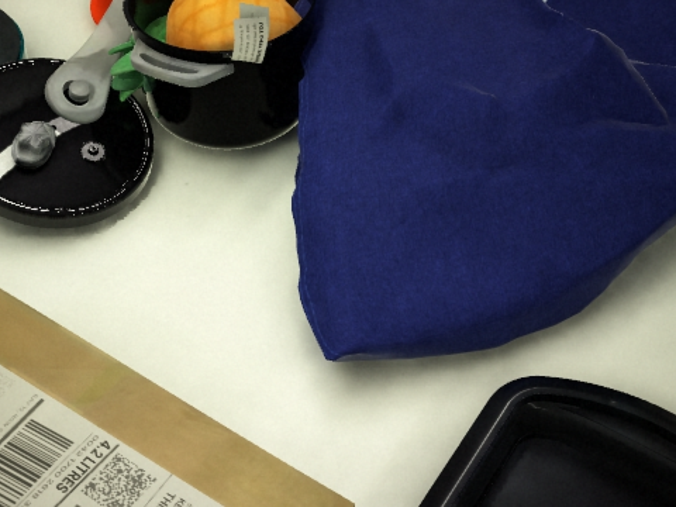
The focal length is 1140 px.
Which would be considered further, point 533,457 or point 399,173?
point 399,173

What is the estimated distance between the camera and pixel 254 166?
27.83 inches

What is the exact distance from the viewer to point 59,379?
0.47 metres

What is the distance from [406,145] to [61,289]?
21.0 centimetres

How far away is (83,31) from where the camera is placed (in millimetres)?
789

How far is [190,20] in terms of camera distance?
2.212 feet

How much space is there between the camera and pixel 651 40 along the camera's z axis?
30.15 inches

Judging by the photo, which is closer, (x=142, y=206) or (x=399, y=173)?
(x=399, y=173)

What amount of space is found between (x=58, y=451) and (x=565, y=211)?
0.30 metres

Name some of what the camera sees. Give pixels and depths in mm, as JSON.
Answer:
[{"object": "black pot lid", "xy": [51, 124], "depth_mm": 679}]

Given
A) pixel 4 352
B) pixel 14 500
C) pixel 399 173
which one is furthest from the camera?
pixel 399 173

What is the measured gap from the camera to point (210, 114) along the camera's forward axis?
683 millimetres

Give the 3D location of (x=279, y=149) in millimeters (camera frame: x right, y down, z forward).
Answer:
(-37, -65, 717)

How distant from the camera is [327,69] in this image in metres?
0.66

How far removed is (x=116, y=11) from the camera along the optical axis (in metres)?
0.74

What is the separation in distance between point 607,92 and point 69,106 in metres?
0.32

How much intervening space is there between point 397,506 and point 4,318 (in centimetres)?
21.0

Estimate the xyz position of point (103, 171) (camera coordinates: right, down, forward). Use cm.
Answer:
(-13.9, -4.9, 67.4)
